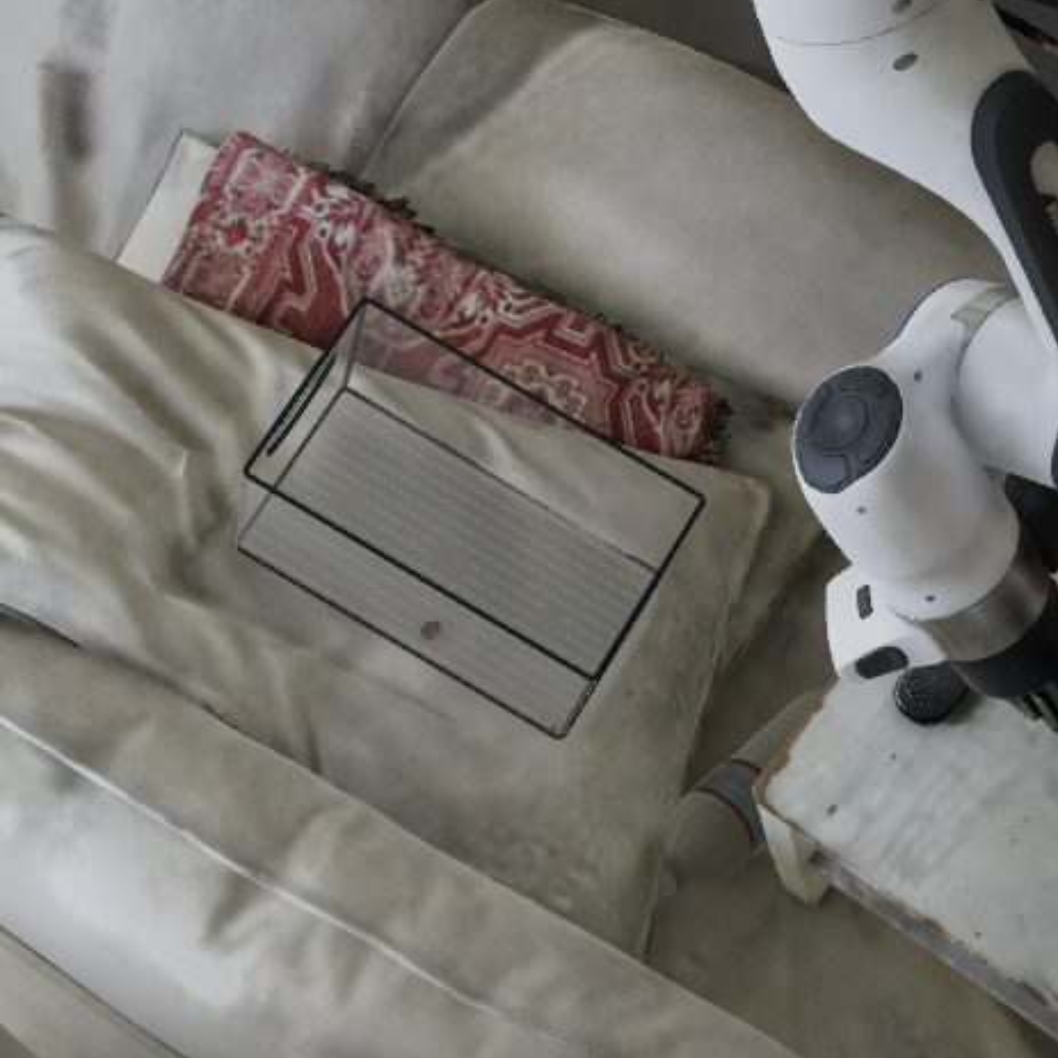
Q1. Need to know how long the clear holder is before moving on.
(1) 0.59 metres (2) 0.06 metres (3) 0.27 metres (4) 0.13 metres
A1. 3

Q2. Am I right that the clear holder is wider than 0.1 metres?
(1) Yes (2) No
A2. 1

